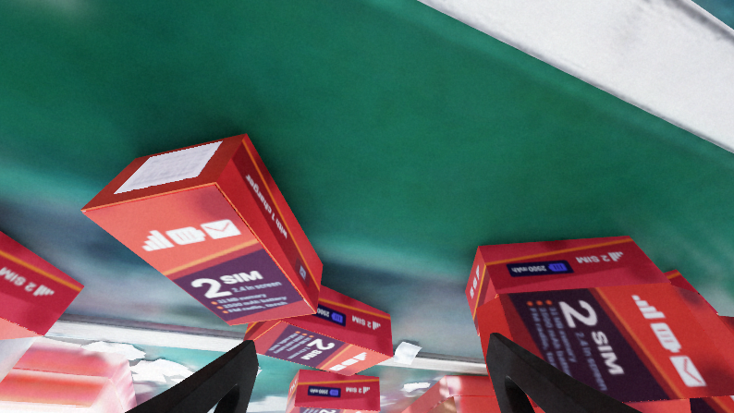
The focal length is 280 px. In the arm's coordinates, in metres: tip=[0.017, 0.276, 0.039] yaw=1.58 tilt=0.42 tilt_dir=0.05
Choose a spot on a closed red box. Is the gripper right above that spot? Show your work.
Closed red box: pixel (260, 251)
Spot straight below the gripper: (368, 164)
Gap right in the picture ≈ -0.070 m
Gap up in the picture ≈ -0.029 m
Picture right, in the arm's axes = (cos(yaw), sin(yaw)) = (cos(1.58), sin(1.58)) = (-0.009, 1.000)
Picture up, in the arm's axes = (-sin(yaw), cos(yaw)) = (-1.000, -0.009)
Move = gap right × picture right + gap up × picture up = -0.070 × (-0.009, 1.000) + (-0.029) × (-1.000, -0.009) = (0.030, -0.070) m
Goal = tip + move = (0.017, 0.276) + (0.030, -0.070) = (0.047, 0.206) m
Length of the move = √(0.030² + (-0.070)²) = 0.076 m
Lined up (within 0.02 m)? 0.076 ≥ 0.02, so no
